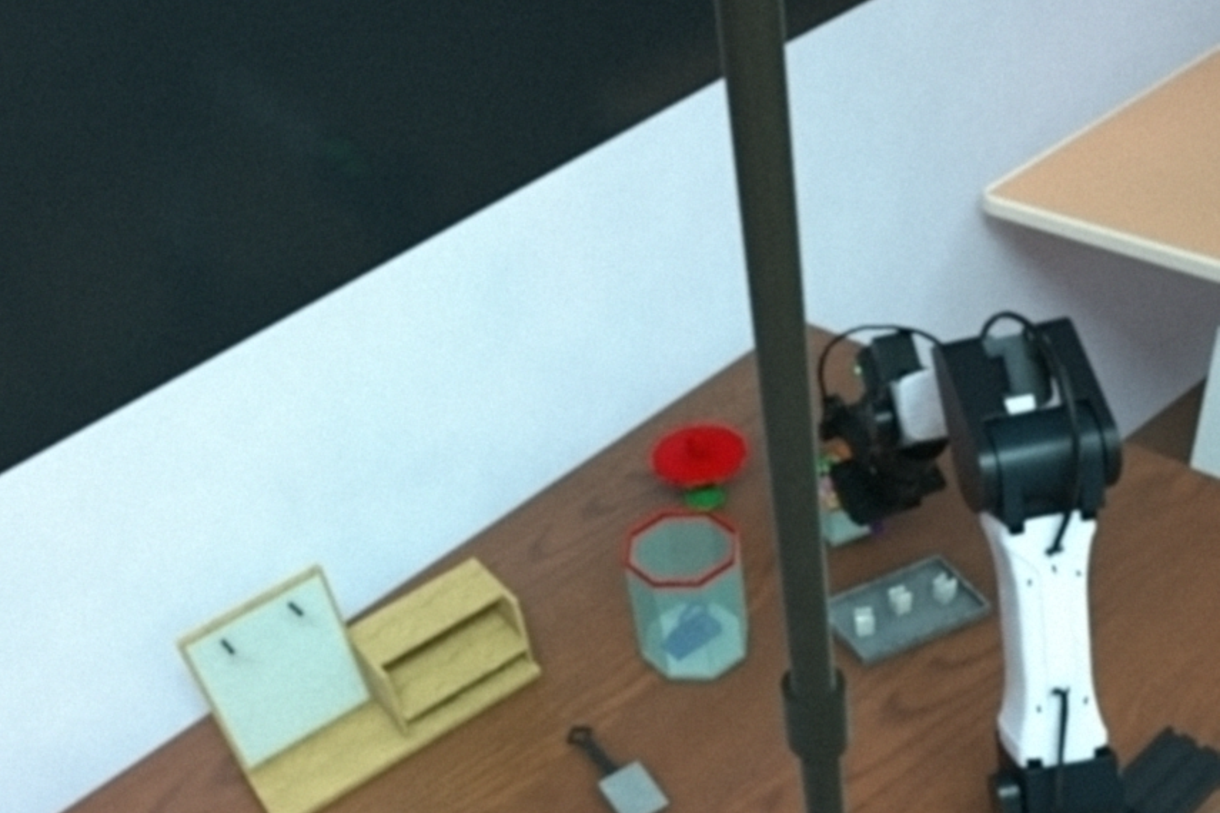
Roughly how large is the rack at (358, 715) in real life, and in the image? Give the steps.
Real span ≈ 32.1 cm
Edge pixels: (225, 737), (503, 586)
Apparent span = √((503 − 225)² + (737 − 586)²) = 316 px
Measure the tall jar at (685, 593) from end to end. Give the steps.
Real span ≈ 17.3 cm
Edge pixels: (677, 510), (695, 678)
Apparent span = √((695 − 677)² + (678 − 510)²) = 169 px
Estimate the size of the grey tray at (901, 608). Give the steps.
Real span ≈ 14.9 cm
Edge pixels: (837, 636), (967, 583)
Apparent span = √((967 − 837)² + (636 − 583)²) = 140 px
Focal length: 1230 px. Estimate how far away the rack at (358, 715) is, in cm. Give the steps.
Distance from the camera = focal length × real span ÷ apparent span = 1230 × 32.1 ÷ 316 = 124.9 cm
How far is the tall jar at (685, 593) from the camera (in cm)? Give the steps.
Distance from the camera = focal length × real span ÷ apparent span = 1230 × 17.3 ÷ 169 = 125.9 cm
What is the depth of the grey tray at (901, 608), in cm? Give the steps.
Distance from the camera = focal length × real span ÷ apparent span = 1230 × 14.9 ÷ 140 = 130.9 cm
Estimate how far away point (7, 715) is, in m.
1.244
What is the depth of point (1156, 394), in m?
2.481
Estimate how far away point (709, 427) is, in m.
1.464
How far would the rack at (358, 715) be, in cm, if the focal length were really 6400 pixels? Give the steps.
Distance from the camera = focal length × real span ÷ apparent span = 6400 × 32.1 ÷ 316 = 650.1 cm
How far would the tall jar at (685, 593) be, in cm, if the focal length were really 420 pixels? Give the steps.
Distance from the camera = focal length × real span ÷ apparent span = 420 × 17.3 ÷ 169 = 43.0 cm
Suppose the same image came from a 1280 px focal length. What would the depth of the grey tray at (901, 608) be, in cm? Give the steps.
Distance from the camera = focal length × real span ÷ apparent span = 1280 × 14.9 ÷ 140 = 136.2 cm
